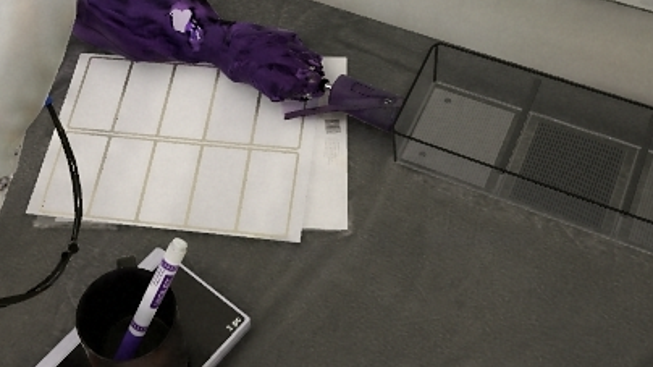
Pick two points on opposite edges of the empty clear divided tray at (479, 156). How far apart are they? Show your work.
True size ~ 13.7 cm
Edges: (564, 224), (608, 93)
Apparent size = sqrt((608 - 564)**2 + (224 - 93)**2) = 138 px
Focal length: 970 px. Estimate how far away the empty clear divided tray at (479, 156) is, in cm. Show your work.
Depth = focal length * true size / apparent size = 970 * 13.7 / 138 = 96.3 cm
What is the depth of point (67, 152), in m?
0.710
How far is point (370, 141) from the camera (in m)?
1.005
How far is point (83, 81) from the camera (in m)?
1.090
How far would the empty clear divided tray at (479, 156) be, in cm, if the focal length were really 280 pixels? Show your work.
Depth = focal length * true size / apparent size = 280 * 13.7 / 138 = 27.8 cm
